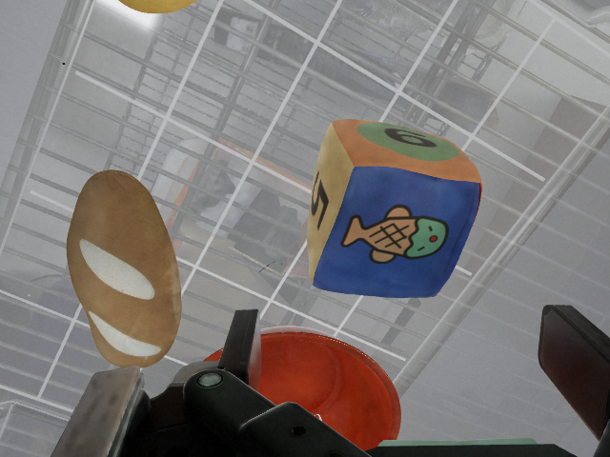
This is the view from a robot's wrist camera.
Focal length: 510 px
* **d(the surface at (343, 130), the colourful toy cube seen at (407, 241)):** 71 mm
* **depth of the colourful toy cube seen at (407, 241):** 266 mm
* **z offset the surface at (104, 281) from the surface at (103, 388):** 196 mm
* **estimated depth of the surface at (343, 130):** 284 mm
